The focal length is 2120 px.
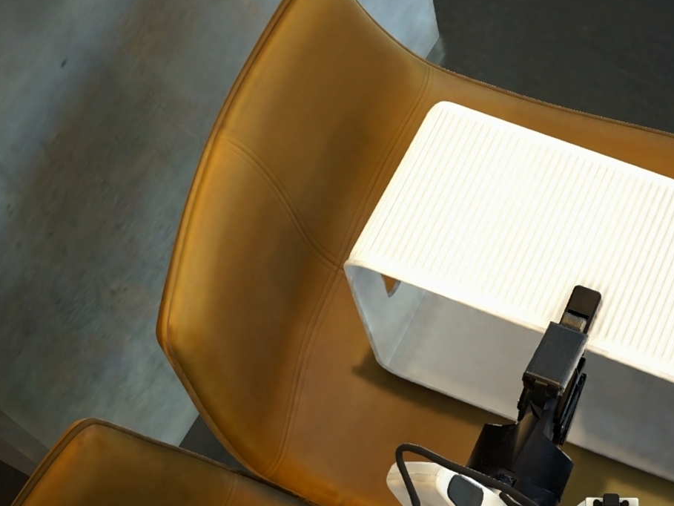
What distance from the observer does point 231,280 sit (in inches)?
67.53

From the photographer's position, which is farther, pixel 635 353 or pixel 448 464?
pixel 635 353

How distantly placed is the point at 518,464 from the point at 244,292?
31.8cm

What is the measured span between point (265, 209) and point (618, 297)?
0.315 meters

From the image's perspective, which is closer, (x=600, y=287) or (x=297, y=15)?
(x=600, y=287)

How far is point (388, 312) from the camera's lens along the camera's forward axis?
6.050ft

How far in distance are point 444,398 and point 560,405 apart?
338mm

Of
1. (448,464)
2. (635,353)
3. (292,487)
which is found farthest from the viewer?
(292,487)

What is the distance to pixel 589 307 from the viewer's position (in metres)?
1.595

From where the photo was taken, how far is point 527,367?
5.036 feet

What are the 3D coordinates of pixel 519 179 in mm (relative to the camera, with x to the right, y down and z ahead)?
(143, -58, 1656)

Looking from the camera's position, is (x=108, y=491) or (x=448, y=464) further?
(x=108, y=491)

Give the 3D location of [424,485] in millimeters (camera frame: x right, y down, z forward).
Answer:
(62, 165, 1502)

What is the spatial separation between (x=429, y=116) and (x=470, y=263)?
0.137 metres

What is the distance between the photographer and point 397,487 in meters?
1.532

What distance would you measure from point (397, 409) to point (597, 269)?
1.116 ft

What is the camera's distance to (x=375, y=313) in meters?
1.808

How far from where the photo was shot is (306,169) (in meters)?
1.811

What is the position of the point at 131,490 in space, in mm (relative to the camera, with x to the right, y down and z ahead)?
(-167, 192, 1717)

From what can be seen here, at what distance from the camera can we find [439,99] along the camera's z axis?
6.369 feet

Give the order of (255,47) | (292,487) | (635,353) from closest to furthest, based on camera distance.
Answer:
(635,353) → (255,47) → (292,487)

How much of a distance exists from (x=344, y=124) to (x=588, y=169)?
279mm

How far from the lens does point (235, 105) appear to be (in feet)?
5.590
